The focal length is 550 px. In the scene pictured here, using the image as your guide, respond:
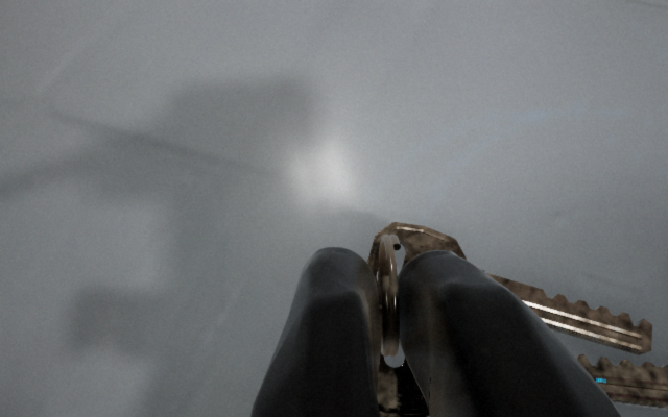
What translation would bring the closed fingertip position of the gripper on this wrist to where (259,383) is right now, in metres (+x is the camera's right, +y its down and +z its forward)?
(-0.030, 0.034, 0.043)

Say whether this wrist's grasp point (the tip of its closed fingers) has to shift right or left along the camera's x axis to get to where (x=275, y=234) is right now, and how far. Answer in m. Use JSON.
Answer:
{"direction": "left", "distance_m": 0.028}

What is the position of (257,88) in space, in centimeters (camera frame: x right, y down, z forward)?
(-2.8, -4.3, 19.9)

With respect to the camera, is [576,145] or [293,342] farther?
[576,145]

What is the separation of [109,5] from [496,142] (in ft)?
0.546

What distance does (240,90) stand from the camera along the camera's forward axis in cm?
20.0

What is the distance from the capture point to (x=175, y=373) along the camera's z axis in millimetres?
152

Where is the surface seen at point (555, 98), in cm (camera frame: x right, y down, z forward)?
(7.4, -3.7, 18.5)

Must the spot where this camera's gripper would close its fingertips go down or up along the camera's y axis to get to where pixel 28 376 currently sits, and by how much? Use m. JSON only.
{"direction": "down", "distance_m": 0.035}

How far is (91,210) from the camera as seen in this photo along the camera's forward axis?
0.180 metres

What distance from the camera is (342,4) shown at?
216 millimetres

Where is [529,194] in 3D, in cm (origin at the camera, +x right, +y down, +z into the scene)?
(6.0, -0.4, 16.8)

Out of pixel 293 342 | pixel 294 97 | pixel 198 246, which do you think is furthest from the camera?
pixel 294 97

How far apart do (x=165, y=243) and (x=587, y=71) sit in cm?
15.1

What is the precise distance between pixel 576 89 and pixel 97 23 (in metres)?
0.185

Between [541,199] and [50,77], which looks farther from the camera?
[50,77]

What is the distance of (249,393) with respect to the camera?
14.7cm

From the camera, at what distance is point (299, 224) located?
17.1 centimetres

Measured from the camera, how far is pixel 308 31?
0.691ft

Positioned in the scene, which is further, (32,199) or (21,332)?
(32,199)

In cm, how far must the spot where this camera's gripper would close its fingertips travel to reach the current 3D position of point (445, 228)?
6.5

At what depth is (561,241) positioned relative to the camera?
0.524ft

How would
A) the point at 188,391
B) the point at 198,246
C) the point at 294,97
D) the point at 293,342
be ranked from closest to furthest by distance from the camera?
the point at 293,342 → the point at 188,391 → the point at 198,246 → the point at 294,97

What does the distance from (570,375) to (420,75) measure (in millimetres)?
149

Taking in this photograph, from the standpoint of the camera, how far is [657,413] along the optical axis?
0.445 feet

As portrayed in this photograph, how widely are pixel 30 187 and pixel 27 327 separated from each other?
0.166 feet

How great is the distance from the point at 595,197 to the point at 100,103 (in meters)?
0.172
